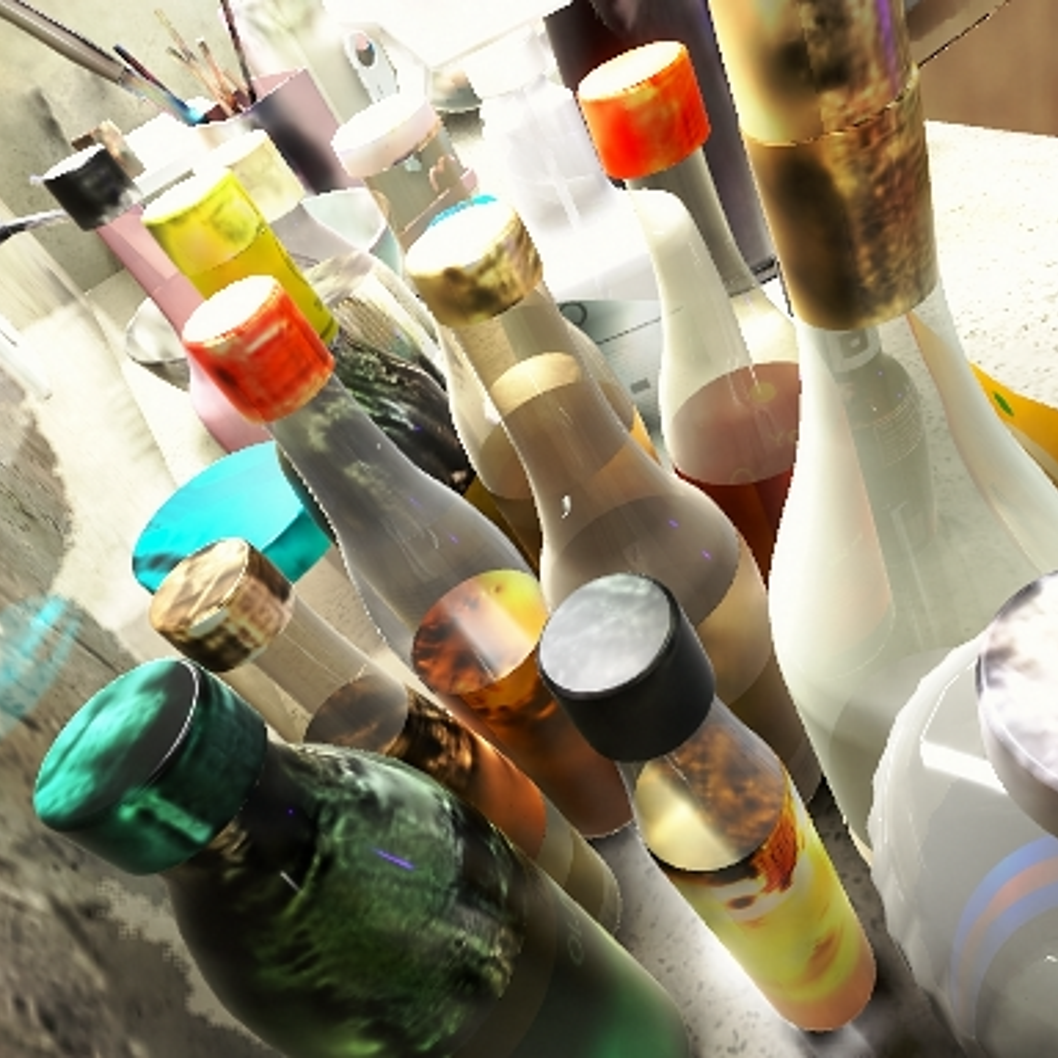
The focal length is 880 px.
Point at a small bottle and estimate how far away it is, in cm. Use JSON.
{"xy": [703, 778], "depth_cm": 18.1}
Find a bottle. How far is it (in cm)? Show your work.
Pixel: (417, 194)
Edge pixels: (369, 193), (443, 143)
Size in the image = √((443 − 369)² + (193 − 143)²) = 89 px
Actual size ≈ 2.4 cm
Depth = focal length × actual size / size in the image = 880 × 2.4 / 89 = 23.7 cm
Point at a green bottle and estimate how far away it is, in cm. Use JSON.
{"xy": [351, 855], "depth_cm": 16.9}
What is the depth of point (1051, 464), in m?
0.230
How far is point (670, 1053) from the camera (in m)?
0.273
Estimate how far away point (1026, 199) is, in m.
0.558
